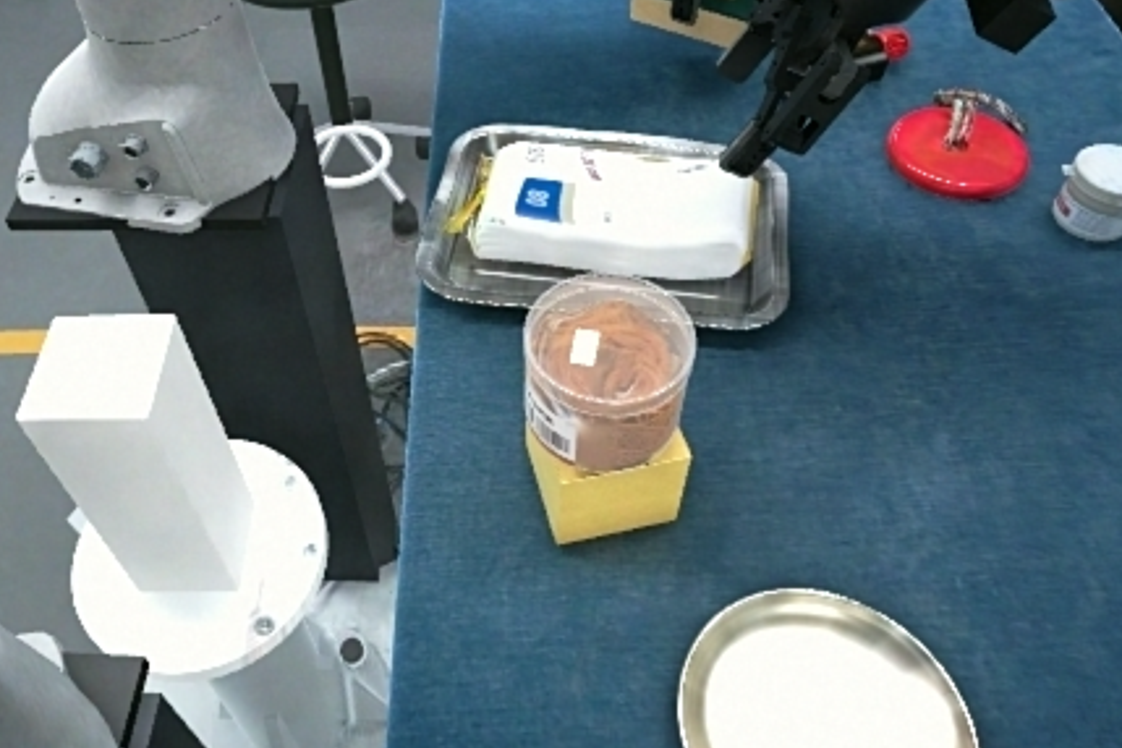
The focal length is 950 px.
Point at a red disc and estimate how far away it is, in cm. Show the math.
Position in the image: (995, 166)
Edge pixels: (887, 145), (1024, 145)
Apparent span = 1024 - 887 = 137 px
Real span ≈ 9.7 cm
Distance from the camera = focal length * real span / apparent span = 950 * 9.7 / 137 = 67.3 cm
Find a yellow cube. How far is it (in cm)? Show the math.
Position in the image: (613, 500)
Edge pixels: (536, 480), (682, 488)
Apparent span = sqrt((682 - 536)^2 + (488 - 480)^2) = 146 px
Real span ≈ 8.2 cm
Distance from the camera = focal length * real span / apparent span = 950 * 8.2 / 146 = 53.4 cm
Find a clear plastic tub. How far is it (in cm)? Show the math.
Position in the image: (605, 445)
Edge pixels: (526, 416), (677, 431)
Apparent span = sqrt((677 - 526)^2 + (431 - 416)^2) = 152 px
Real span ≈ 7.7 cm
Distance from the camera = focal length * real span / apparent span = 950 * 7.7 / 152 = 48.1 cm
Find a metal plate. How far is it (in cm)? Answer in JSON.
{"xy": [778, 689], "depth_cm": 47.6}
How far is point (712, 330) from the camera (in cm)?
63.1
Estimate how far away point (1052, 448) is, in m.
0.56
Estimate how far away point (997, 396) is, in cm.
58.2
